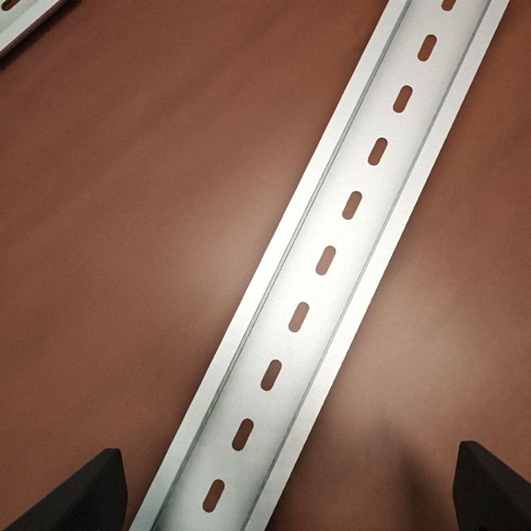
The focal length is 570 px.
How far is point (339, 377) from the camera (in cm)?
17.5
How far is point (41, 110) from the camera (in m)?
0.20
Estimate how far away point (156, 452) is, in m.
0.17
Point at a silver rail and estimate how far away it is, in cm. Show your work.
Pixel: (346, 173)
Edge pixels: (271, 241), (373, 292)
Size in the image = √((373 - 271)² + (292 - 241)²) = 114 px
Physical size ≈ 3.5 cm
Depth = focal length · physical size / size in the image = 570 · 3.5 / 114 = 17.5 cm
